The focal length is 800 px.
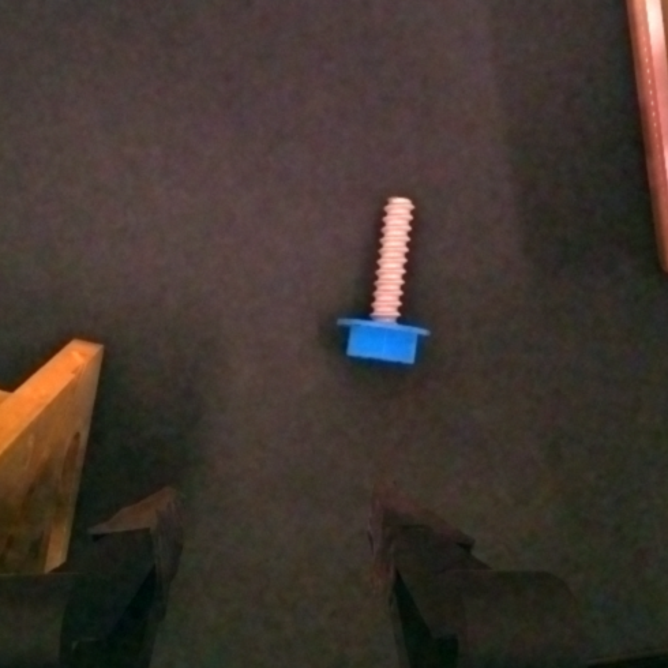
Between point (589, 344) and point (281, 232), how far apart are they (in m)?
0.127

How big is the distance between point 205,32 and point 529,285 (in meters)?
0.153

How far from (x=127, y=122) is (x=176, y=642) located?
21.8 centimetres

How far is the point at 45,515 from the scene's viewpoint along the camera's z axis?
0.274 m

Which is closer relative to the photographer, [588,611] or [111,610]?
[111,610]

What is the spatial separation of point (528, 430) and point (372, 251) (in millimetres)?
95

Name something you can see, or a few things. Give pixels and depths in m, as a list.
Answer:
- blue headed bolt (396, 338): 0.283 m

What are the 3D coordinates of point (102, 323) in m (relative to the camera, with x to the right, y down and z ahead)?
(-0.091, -0.004, 0.310)

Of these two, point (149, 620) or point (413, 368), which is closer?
point (149, 620)

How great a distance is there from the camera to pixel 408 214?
0.958ft

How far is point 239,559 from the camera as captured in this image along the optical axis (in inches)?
13.16

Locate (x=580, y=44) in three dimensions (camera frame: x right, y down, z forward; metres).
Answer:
(0.088, -0.104, 0.289)

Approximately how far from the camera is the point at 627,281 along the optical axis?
30.9 centimetres

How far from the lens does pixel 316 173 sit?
29.8 cm

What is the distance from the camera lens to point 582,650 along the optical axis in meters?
0.127

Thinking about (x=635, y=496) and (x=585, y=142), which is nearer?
(x=585, y=142)

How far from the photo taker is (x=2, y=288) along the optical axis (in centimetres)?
30.6

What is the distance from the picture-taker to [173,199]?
0.299 metres
